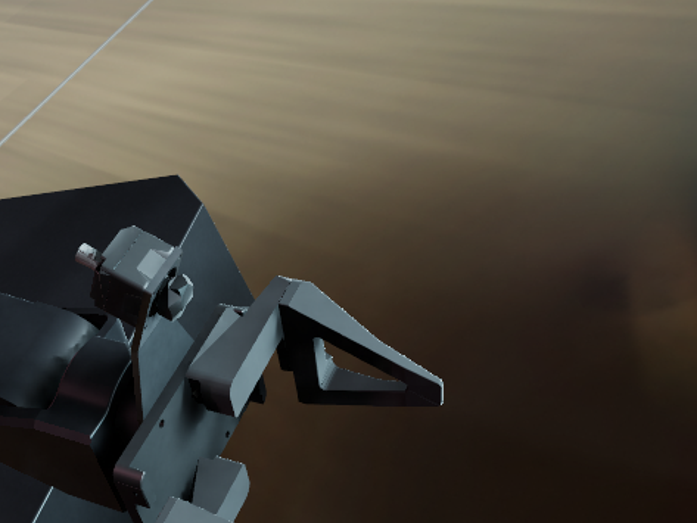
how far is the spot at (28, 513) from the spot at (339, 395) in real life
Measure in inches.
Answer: 16.4 inches.
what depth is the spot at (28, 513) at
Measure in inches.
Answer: 26.8 inches.
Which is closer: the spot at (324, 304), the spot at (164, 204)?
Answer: The spot at (324, 304).
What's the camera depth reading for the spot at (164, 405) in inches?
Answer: 13.3 inches.
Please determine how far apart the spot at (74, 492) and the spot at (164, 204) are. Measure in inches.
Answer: 25.2 inches.
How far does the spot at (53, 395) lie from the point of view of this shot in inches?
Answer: 14.4 inches.
